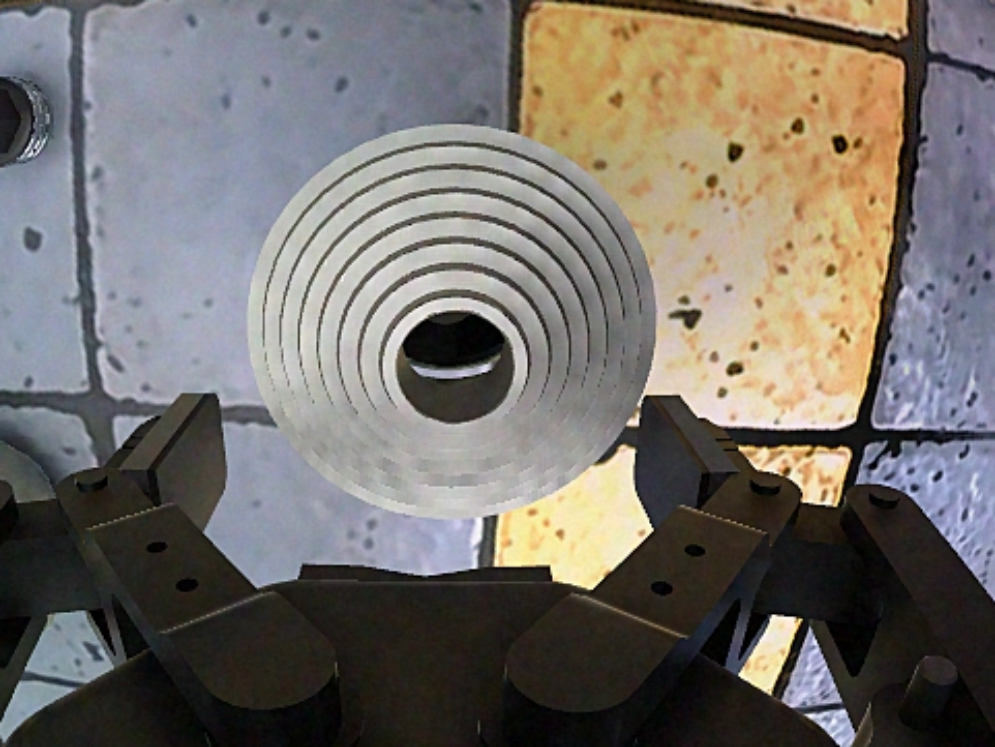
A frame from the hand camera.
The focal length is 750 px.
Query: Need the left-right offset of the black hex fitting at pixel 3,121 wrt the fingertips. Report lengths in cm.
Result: Left by 14.0 centimeters
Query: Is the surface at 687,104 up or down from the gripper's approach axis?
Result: Up
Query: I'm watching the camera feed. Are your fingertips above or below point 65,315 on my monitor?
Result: Below
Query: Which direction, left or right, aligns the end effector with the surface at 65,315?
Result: Left
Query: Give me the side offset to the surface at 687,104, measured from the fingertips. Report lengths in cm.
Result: Right by 8.7 centimeters
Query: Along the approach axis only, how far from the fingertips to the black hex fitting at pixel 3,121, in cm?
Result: 7.8 centimeters
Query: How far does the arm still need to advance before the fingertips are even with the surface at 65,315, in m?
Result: 0.108 meters
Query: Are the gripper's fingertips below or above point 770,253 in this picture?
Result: Below
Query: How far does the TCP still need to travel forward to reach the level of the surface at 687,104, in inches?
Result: 4.3 inches
